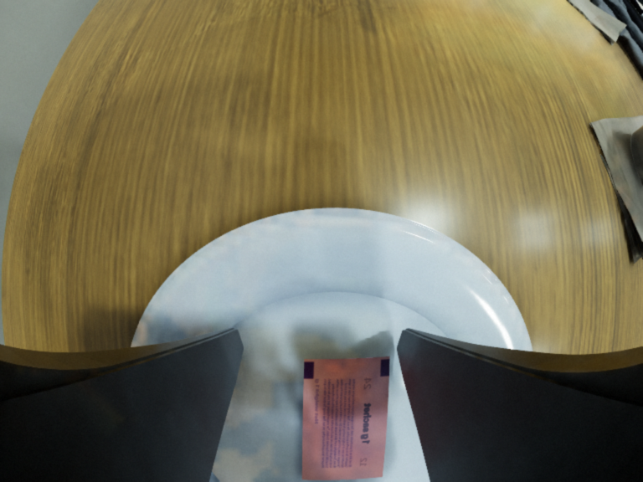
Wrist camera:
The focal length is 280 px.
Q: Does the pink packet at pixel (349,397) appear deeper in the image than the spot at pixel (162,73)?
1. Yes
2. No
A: 2
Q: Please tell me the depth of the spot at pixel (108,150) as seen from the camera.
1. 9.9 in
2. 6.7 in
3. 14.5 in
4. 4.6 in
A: 4
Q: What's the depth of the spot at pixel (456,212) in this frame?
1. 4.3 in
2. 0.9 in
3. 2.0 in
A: 1
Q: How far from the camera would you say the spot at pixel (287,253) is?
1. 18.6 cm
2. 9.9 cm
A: 2
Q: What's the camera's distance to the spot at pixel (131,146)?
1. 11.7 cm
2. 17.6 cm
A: 1
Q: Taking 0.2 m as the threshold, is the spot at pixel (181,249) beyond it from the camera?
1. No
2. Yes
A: 1
